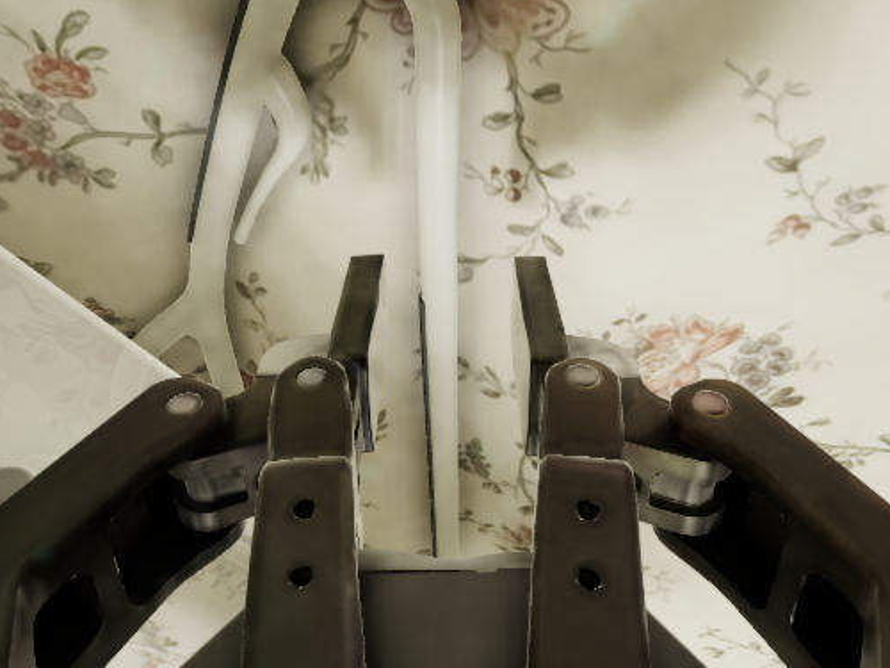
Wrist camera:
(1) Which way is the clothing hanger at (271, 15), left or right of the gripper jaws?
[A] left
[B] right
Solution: [A]
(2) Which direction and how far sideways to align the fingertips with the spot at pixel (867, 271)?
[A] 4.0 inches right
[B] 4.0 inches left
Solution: [A]
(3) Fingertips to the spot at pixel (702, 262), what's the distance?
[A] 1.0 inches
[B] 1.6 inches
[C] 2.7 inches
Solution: [C]
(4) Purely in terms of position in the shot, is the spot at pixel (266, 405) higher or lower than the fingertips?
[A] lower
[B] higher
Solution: [A]
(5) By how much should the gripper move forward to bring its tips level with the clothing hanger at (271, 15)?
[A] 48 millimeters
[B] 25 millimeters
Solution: [B]
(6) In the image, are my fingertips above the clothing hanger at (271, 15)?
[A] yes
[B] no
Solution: [B]
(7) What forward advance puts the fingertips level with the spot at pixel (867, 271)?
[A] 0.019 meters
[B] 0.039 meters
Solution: [A]
